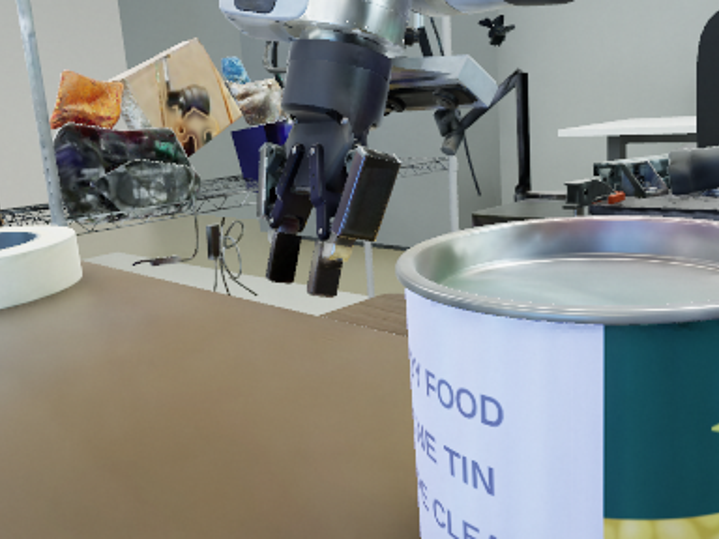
If I'm looking through this camera, how far away is the spot at pixel (645,388)? 9.3 centimetres
Which one is closer up, the spot at pixel (650,277) or the spot at pixel (396,500)? The spot at pixel (650,277)
What's the distance to the spot at pixel (498,523) from the camera position? 10.7 centimetres
